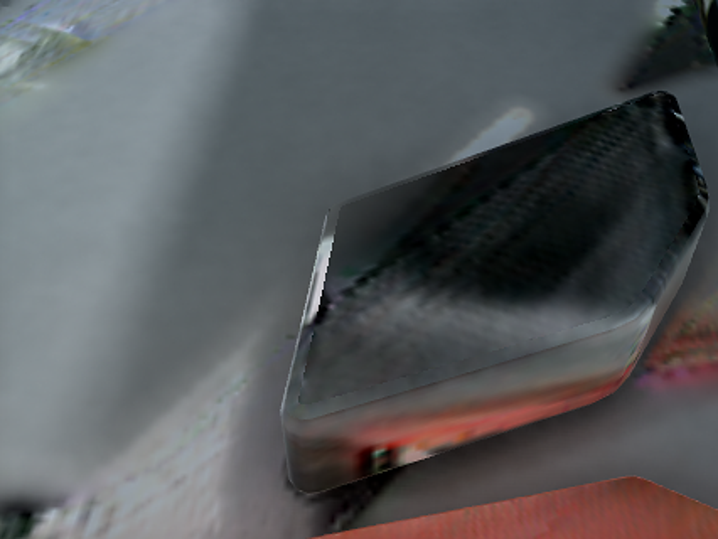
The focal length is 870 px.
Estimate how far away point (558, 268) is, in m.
0.160
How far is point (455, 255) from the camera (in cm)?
16.1
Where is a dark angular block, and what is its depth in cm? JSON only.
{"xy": [511, 334], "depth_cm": 14.8}
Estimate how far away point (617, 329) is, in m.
0.152
